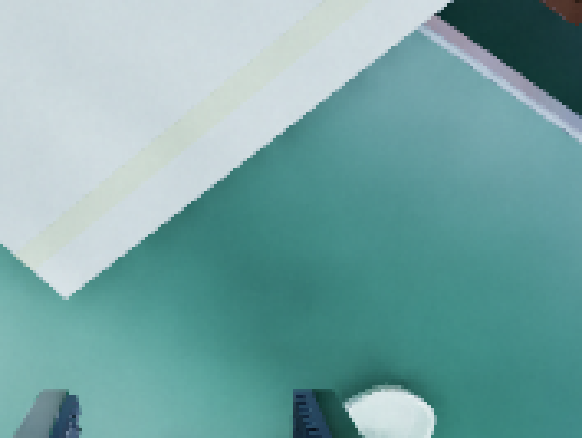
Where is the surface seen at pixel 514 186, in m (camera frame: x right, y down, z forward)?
(0.056, -0.008, 0.244)

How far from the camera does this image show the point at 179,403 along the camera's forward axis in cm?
26.9

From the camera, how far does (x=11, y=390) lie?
0.261 meters

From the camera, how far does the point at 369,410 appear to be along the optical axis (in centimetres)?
27.5

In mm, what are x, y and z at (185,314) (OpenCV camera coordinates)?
(-29, 26, 254)

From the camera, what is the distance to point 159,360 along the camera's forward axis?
0.261 metres

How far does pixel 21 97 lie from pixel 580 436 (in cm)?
19.4

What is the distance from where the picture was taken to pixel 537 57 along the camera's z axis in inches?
41.49

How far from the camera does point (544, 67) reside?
1060 mm

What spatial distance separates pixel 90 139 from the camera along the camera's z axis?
0.730ft

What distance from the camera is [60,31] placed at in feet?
0.685

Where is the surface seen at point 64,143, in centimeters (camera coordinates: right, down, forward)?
(-5.6, -1.9, 22.2)

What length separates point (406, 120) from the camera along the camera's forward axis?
0.759ft
